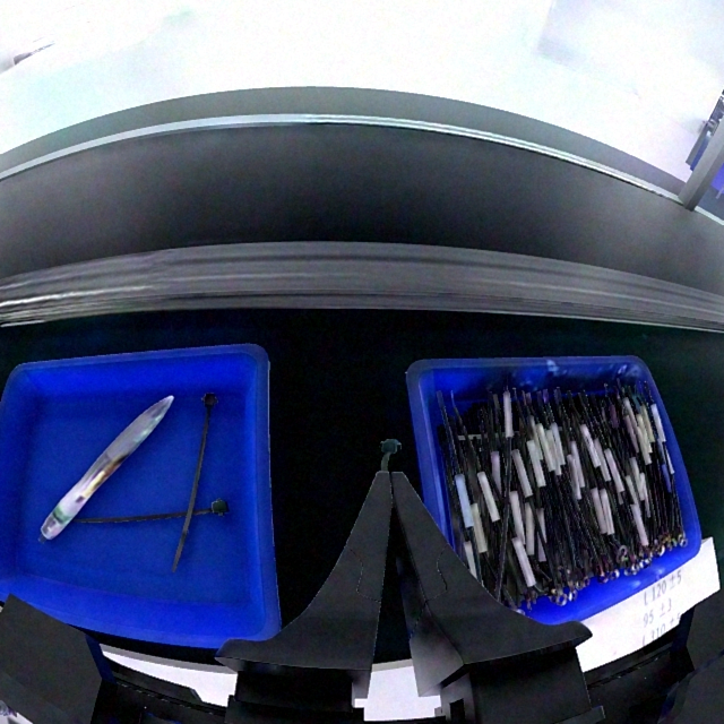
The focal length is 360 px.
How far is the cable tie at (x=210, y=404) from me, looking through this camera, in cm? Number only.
21.8
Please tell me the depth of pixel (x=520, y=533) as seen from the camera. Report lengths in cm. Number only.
17.4
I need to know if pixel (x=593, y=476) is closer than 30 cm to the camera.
yes
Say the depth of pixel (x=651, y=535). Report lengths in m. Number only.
0.172
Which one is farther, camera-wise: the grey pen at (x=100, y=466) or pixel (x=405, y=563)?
grey pen at (x=100, y=466)
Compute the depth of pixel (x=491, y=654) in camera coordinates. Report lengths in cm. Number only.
4.4
